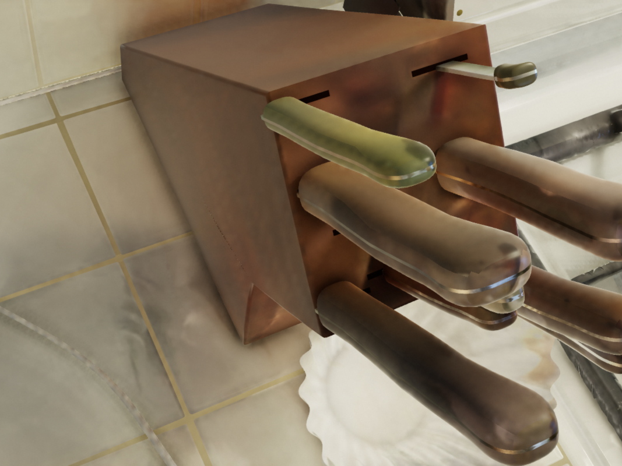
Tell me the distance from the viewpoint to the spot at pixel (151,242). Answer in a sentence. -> The camera is 632mm from the spot at pixel (151,242).
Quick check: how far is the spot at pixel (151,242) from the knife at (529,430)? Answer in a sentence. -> That's roughly 356mm.
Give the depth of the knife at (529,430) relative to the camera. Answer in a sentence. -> It's about 324mm away.
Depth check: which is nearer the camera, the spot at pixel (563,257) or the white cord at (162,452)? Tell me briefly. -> Closer: the white cord at (162,452)
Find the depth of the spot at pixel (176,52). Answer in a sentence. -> I'd say 572mm.
